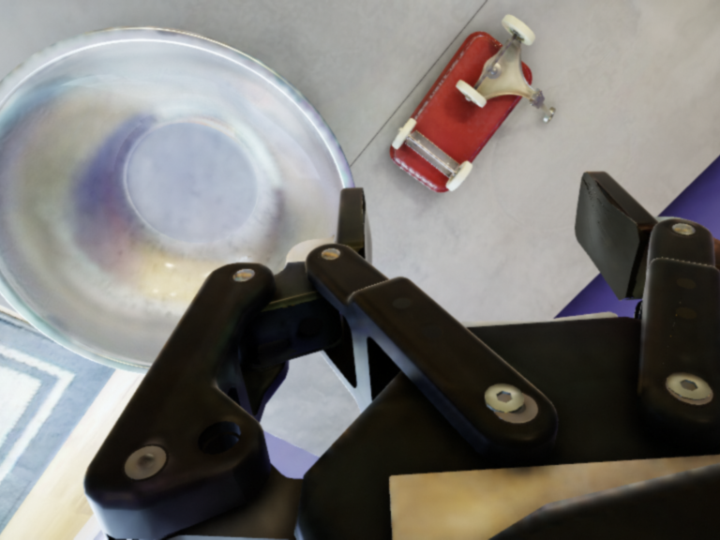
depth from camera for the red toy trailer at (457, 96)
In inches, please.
13.4

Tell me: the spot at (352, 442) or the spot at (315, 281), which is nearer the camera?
spot at (352, 442)

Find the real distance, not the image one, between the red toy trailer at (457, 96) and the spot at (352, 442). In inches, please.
11.8

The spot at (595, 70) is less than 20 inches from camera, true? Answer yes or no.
yes

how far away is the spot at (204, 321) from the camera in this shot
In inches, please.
4.0

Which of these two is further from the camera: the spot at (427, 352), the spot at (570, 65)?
spot at (570, 65)

